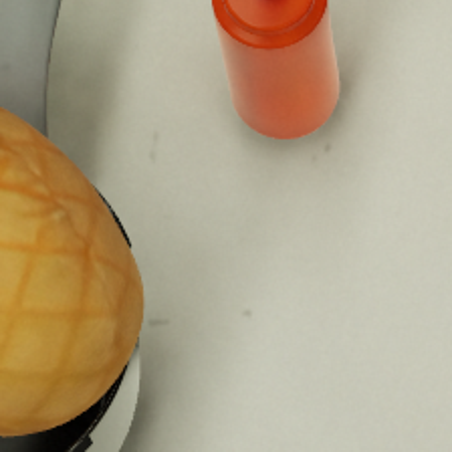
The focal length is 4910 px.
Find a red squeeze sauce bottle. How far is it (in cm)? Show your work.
Location: (289, 7)
Edges: (220, 46), (331, 32)
Size in the image = √((331 - 220)² + (46 - 32)²) = 112 px
Physical size ≈ 3.5 cm
Distance from the camera = focal length × physical size / size in the image = 4910 × 3.5 / 112 = 153.4 cm
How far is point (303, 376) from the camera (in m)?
1.545
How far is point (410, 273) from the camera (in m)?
1.557
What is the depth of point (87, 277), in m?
1.420
